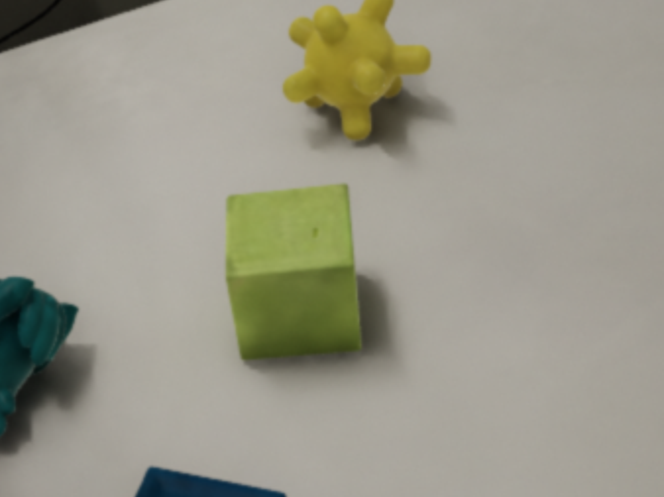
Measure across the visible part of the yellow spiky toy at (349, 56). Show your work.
Real span ≈ 6.5 cm
Endpoints: (306, 105), (388, 15)
Apparent span = √((388 − 306)² + (105 − 15)²) = 122 px
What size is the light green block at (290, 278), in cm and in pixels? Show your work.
Real span ≈ 7.4 cm
Endpoints: (283, 190), (297, 355)
Apparent span = √((297 − 283)² + (355 − 190)²) = 166 px
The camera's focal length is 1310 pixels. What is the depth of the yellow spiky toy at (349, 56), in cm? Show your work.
Depth = focal length × real span / apparent span = 1310 × 6.5 / 122 = 69.8 cm
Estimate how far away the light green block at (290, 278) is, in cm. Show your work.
Depth = focal length × real span / apparent span = 1310 × 7.4 / 166 = 58.4 cm
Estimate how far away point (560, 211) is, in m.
0.62
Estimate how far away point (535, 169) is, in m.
0.65
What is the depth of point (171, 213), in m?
0.67
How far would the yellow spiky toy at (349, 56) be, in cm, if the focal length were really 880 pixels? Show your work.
Depth = focal length × real span / apparent span = 880 × 6.5 / 122 = 46.9 cm
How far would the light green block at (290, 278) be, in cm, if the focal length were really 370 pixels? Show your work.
Depth = focal length × real span / apparent span = 370 × 7.4 / 166 = 16.5 cm
